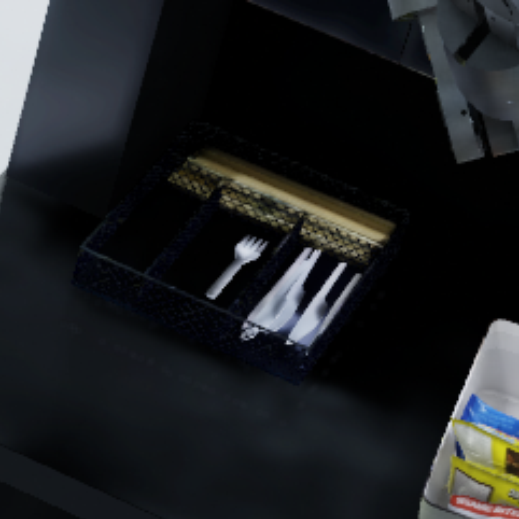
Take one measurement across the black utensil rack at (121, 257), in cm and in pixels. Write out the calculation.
Physical size ≈ 26.4 cm
Edge pixels: (124, 195), (359, 301)
Size in the image = √((359 - 124)² + (301 - 195)²) = 258 px
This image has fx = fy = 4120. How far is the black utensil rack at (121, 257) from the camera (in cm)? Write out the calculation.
Depth = focal length · physical size / size in the image = 4120 · 26.4 / 258 = 421.6 cm
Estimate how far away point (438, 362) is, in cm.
411.9
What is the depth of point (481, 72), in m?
3.37
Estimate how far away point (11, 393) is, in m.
3.90
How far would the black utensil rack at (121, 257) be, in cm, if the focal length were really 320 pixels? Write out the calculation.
Depth = focal length · physical size / size in the image = 320 · 26.4 / 258 = 32.7 cm
